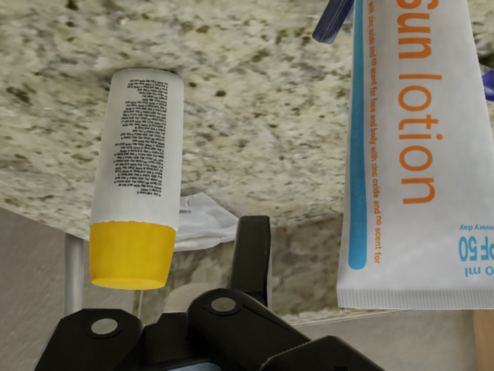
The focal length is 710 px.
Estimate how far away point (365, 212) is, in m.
0.20
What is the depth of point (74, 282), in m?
0.62
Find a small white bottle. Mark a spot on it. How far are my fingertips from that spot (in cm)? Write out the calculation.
Where the fingertips would meet: pixel (432, 234), depth ≈ 17.0 cm
Small white bottle: pixel (149, 191), depth ≈ 34.5 cm
Ahead = object depth − fingertip depth = 34.5 − 17.0 = 17.5 cm
Right of the fingertips ≈ -9.9 cm
Down from the fingertips ≈ -0.9 cm
Straight-line distance = √(ahead² + right² + down²) = √(17.5² + (-9.9)² + (-0.9)²) = 20.1 cm
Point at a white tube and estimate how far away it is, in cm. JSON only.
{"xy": [415, 131], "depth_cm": 20.9}
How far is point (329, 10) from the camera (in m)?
0.29
